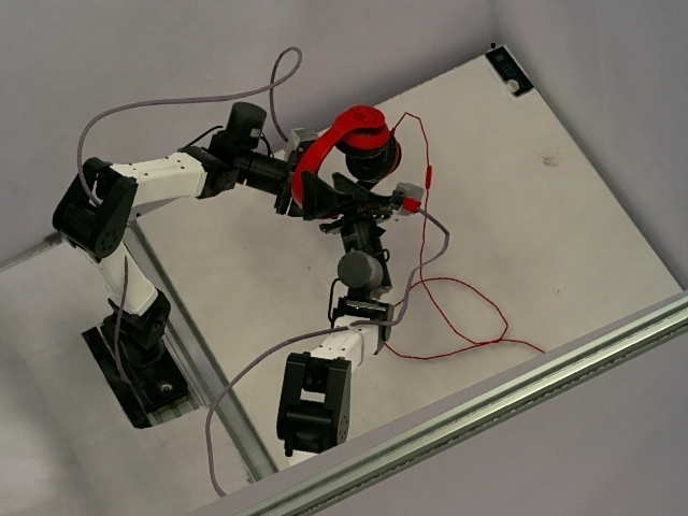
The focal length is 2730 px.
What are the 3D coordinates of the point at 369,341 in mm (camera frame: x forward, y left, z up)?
(4037, -37, -123)

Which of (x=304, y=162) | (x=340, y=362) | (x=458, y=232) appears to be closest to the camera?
(x=340, y=362)

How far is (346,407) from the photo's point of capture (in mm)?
3897

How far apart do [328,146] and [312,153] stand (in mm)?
28

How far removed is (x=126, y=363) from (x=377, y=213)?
1.820 ft

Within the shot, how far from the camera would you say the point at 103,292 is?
452.0cm

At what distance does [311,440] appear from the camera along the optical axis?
388.4 centimetres

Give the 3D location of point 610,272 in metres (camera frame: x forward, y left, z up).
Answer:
(4.415, -0.430, -0.023)

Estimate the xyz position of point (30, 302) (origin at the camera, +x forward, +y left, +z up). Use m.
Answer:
(4.528, 0.519, -0.074)

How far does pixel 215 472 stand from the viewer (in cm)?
428.0

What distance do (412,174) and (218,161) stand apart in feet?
1.492

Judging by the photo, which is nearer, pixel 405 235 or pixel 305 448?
pixel 305 448

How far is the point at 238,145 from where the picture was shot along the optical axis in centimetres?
428.6

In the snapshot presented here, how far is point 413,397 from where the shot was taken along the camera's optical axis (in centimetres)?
431.9

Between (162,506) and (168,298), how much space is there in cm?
41.6

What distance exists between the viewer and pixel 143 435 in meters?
4.339

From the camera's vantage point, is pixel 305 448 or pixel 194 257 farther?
pixel 194 257

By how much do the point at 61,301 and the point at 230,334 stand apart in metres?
0.299

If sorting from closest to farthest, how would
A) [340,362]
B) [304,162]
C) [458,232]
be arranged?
[340,362] → [304,162] → [458,232]

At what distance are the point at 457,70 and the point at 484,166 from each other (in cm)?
21.9

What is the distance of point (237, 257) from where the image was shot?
178.39 inches

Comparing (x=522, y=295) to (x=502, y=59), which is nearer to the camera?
(x=522, y=295)

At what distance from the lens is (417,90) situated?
469.7 cm
